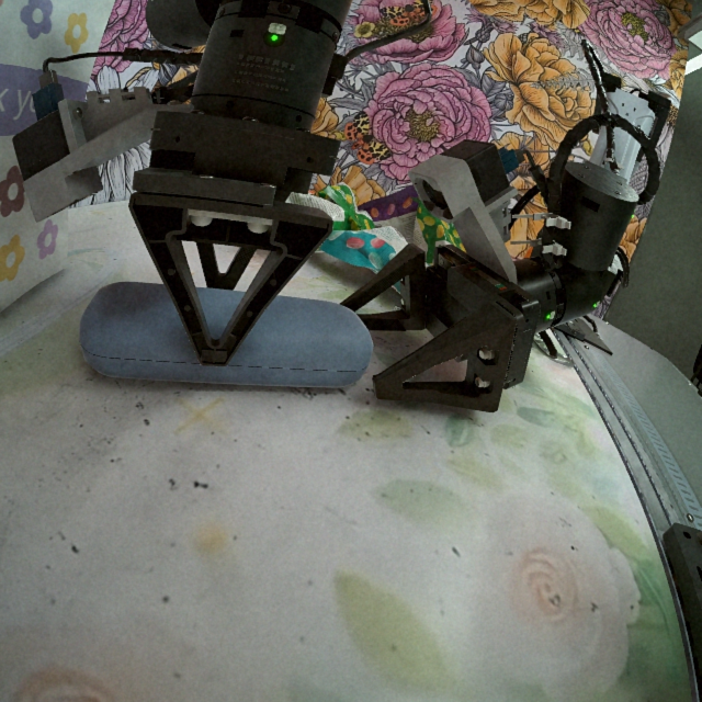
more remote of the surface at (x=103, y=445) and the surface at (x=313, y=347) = The surface at (x=313, y=347)
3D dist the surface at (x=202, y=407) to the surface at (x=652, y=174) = 0.295 m
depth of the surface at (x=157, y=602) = 0.076 m
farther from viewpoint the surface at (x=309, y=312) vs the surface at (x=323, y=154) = The surface at (x=309, y=312)
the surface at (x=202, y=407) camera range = 0.155 m
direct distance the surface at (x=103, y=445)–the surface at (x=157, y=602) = 0.069 m
